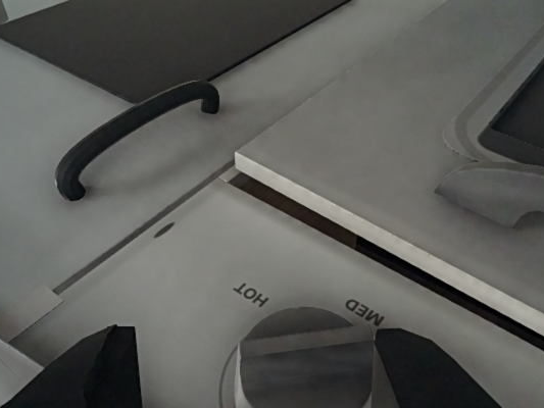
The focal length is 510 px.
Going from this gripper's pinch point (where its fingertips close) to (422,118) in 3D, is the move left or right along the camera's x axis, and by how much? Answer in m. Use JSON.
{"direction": "right", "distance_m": 0.071}

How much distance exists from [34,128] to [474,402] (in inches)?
9.21

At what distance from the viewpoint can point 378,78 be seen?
253mm

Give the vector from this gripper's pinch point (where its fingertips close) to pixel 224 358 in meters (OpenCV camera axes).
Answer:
(-0.011, 0.009, 0.044)

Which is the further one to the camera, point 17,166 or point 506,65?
point 506,65

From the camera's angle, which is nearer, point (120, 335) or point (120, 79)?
point (120, 335)

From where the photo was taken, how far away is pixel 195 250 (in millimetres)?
187

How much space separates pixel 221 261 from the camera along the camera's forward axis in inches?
7.18

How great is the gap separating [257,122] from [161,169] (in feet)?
0.18

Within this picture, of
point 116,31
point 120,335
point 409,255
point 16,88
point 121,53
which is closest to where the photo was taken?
point 120,335

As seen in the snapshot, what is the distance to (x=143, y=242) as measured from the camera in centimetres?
19.0

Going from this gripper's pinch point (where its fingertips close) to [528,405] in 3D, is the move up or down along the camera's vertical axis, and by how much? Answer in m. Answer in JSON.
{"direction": "down", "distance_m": 0.018}

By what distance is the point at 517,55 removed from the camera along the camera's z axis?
0.27 metres

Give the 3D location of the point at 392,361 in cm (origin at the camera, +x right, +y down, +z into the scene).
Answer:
(2.2, 2.9, 9.3)

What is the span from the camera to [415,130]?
221 mm

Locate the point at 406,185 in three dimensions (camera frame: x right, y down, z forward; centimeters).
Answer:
(5.2, -0.7, 19.5)

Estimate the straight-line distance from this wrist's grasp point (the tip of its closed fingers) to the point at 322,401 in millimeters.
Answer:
28

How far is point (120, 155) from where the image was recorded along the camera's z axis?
23.0 cm

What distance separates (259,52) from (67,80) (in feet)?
0.36

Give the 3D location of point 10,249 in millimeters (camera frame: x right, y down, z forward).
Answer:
(-97, 17, 189)

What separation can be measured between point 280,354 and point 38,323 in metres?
0.09

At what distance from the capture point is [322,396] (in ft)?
0.43

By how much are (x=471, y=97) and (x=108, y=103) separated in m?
0.18

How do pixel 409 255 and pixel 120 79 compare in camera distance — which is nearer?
pixel 409 255

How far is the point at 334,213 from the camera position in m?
0.19

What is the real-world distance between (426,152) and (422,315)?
2.97 inches

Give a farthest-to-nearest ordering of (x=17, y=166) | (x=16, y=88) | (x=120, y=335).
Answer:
(x=16, y=88) > (x=17, y=166) > (x=120, y=335)
